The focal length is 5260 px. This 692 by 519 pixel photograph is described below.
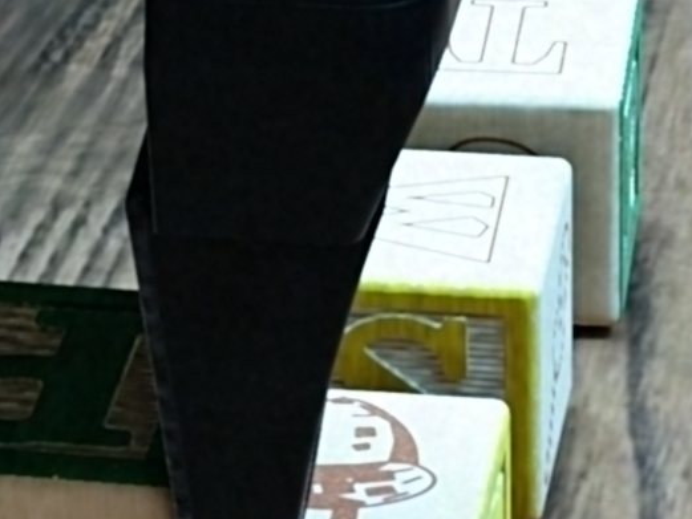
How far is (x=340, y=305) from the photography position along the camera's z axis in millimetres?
380

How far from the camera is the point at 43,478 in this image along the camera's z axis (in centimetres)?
40.5

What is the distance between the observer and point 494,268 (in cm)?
55.4

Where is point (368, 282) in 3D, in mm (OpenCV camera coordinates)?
(2, 2, 554)

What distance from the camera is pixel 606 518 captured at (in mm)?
570

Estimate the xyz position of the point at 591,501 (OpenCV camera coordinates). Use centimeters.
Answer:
(2.7, 2.6, 57.3)

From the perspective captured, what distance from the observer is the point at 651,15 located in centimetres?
67.6

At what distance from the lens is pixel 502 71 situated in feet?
1.952

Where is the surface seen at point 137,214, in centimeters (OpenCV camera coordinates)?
(-1.5, -0.3, 37.4)

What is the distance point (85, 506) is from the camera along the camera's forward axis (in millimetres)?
405

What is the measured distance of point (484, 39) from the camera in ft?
1.975

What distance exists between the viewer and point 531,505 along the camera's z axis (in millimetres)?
564
